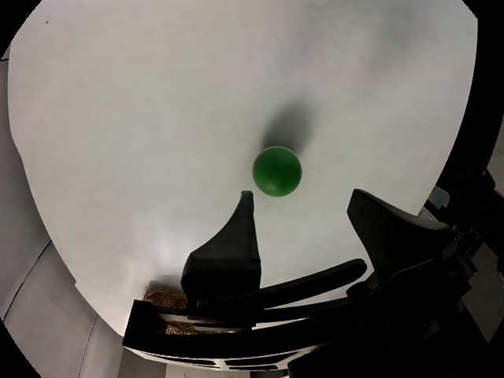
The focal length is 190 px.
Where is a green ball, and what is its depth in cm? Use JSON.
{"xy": [277, 176], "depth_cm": 14.7}
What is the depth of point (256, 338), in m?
0.04
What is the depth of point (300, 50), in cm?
13.4
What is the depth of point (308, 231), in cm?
24.0
